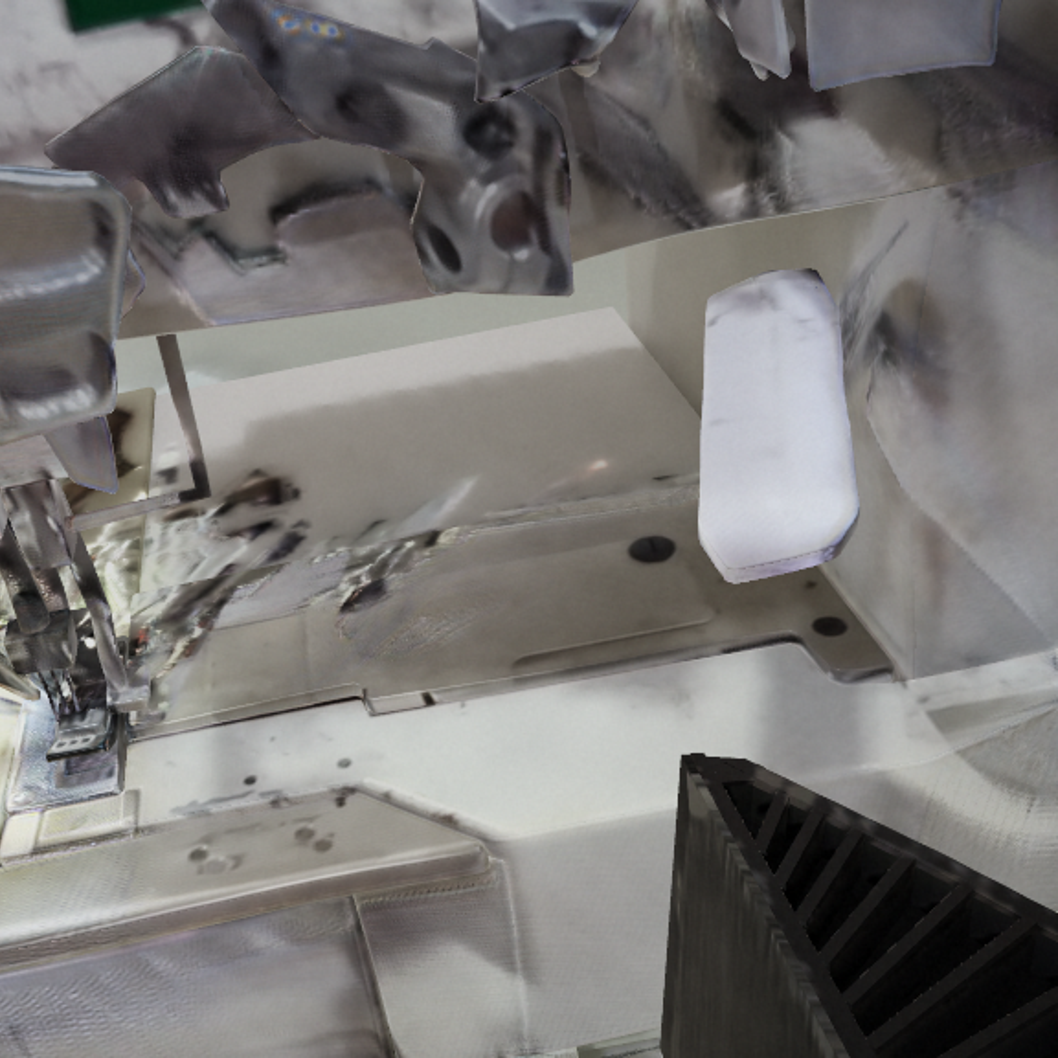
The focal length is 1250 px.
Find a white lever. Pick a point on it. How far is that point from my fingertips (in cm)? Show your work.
Where the fingertips would meet: pixel (262, 848), depth ≈ 10.2 cm
White lever: pixel (768, 511), depth ≈ 17.2 cm
Ahead = object depth - fingertip depth = 17.2 - 10.2 = 7.0 cm
Right of the fingertips ≈ 6.5 cm
Down from the fingertips ≈ -2.8 cm
Straight-line distance = √(ahead² + right² + down²) = √(7.0² + 6.5² + (-2.8)²) = 10.0 cm
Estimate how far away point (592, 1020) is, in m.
0.312
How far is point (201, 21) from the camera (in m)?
0.203
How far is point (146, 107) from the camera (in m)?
0.198
